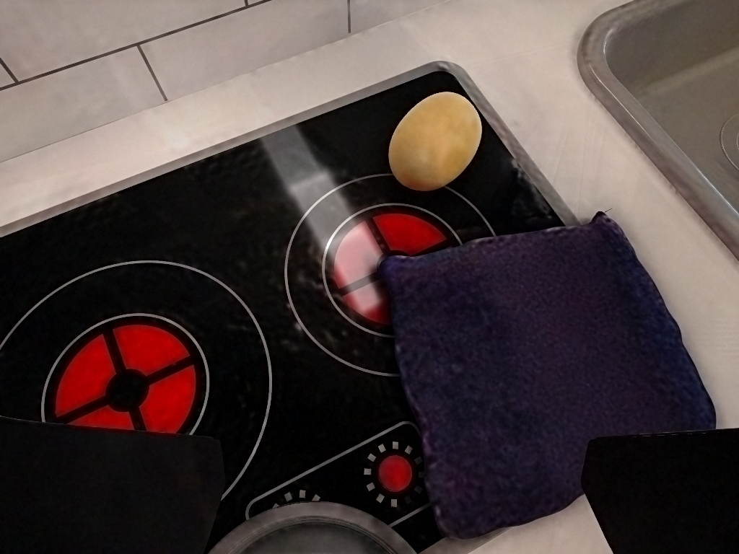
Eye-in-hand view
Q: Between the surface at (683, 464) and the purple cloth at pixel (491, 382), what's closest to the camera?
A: The surface at (683, 464).
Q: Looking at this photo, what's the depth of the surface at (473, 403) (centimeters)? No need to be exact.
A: The depth is 19 cm.
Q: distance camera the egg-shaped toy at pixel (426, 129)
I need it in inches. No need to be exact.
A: Maybe 8 in.
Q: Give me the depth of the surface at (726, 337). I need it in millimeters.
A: I'd estimate 216 mm.
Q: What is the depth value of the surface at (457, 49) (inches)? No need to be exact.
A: About 11 in.
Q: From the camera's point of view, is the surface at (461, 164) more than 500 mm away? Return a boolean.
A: false
